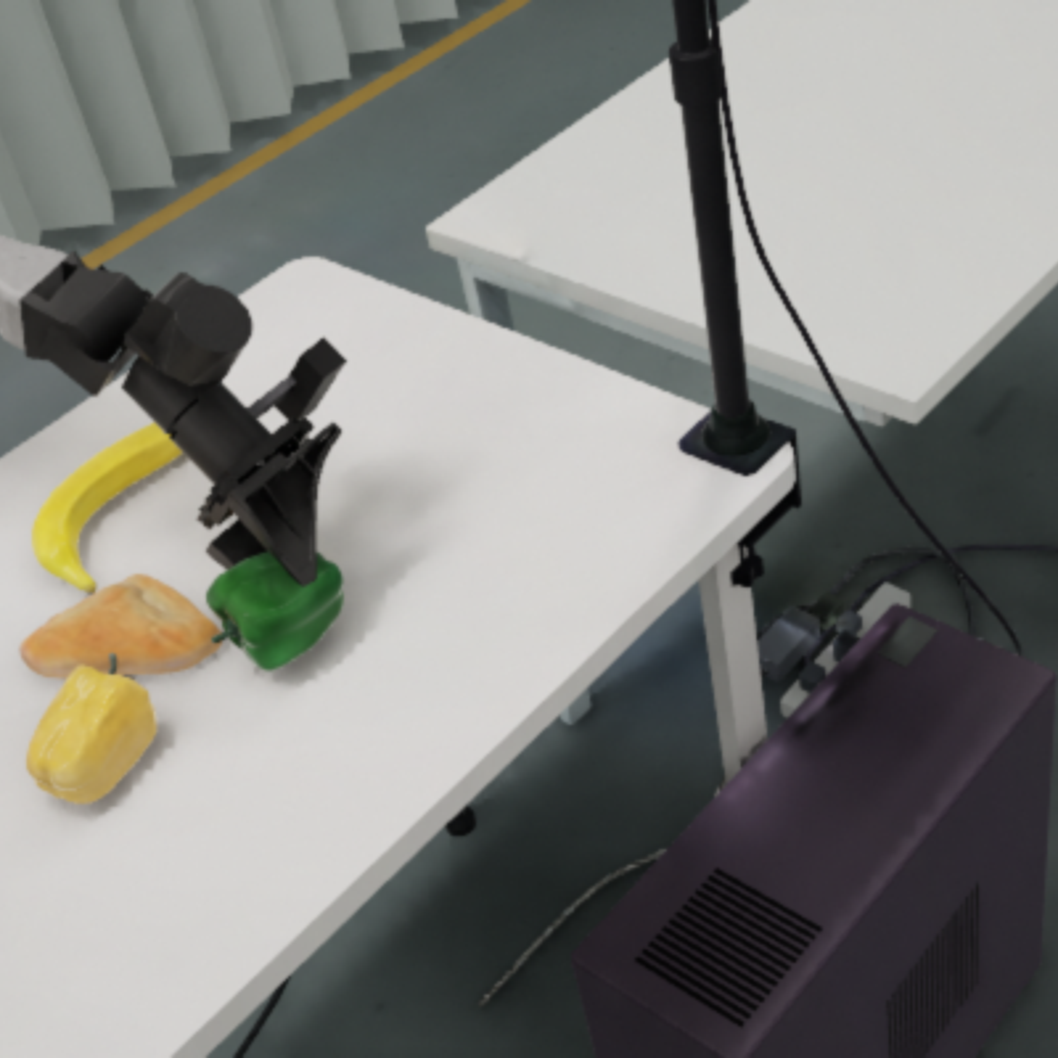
The yellow pepper near x=85, y=760 — how wide is it in reality in feet? Answer: Around 0.2 feet.
Of the computer and the yellow pepper near x=85, y=760, which has the smaller depth? Answer: The yellow pepper.
How distant is the yellow banana near x=117, y=474 from the computer near x=776, y=942 in feet? Answer: Around 2.2 feet.
Of the two, the green pepper near x=260, y=585 and the yellow banana, which is closest to the camera? Answer: The green pepper.
